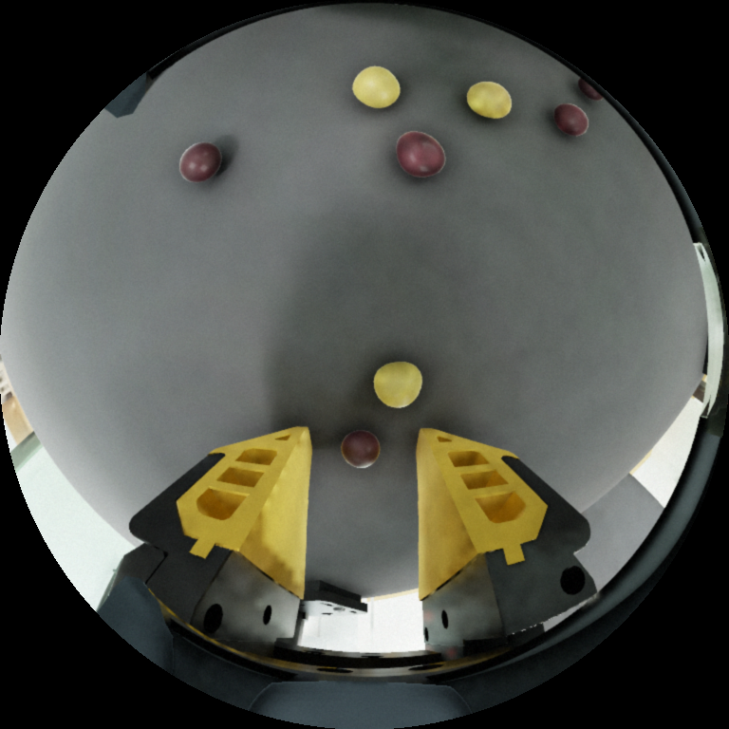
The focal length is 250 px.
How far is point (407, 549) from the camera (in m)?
0.133
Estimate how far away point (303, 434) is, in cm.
8.3
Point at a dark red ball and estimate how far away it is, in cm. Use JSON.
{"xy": [365, 453], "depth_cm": 8.2}
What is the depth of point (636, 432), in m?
0.102
